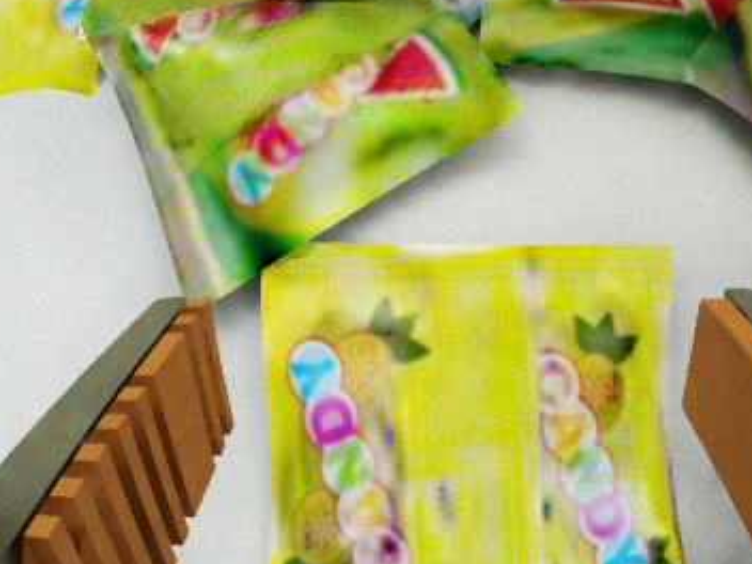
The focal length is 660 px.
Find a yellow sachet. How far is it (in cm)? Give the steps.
Location: (398, 404)
Endpoints: (269, 464), (672, 459)
Size in the image = sqrt((672 - 269)^2 + (464 - 459)^2) = 403 px
True size: about 5.6 cm
Distance from the camera = focal length * true size / size in the image = 660 * 5.6 / 403 = 9.2 cm
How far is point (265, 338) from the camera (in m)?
0.09
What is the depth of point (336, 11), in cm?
8.7
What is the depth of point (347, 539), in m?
0.09
